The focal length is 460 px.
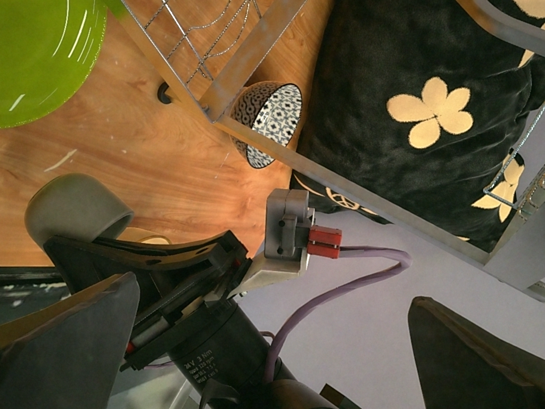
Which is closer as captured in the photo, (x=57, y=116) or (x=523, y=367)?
(x=523, y=367)

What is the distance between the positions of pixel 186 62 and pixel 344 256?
0.302m

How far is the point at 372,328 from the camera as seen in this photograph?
896 millimetres

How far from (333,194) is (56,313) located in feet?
2.337

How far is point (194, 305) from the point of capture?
1.028ft

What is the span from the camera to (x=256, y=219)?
83.5 cm

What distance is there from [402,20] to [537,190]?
0.309 metres

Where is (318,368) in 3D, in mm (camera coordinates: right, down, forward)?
(92, 326, 925)

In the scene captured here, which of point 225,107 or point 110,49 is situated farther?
point 225,107

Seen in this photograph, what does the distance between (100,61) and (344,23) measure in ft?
1.155

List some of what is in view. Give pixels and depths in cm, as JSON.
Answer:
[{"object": "silver metal dish rack", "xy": [510, 267], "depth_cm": 30.0}, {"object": "grey mug", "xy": [89, 213], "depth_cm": 31.8}]

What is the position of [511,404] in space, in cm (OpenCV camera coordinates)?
(4.4, 3.7, 8.5)

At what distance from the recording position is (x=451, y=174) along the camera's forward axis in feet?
2.299

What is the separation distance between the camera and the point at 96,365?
0.119 metres

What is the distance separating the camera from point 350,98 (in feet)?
2.113

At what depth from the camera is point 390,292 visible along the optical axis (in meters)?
0.892

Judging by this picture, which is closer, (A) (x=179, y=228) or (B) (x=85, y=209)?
(B) (x=85, y=209)

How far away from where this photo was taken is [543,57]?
685 mm
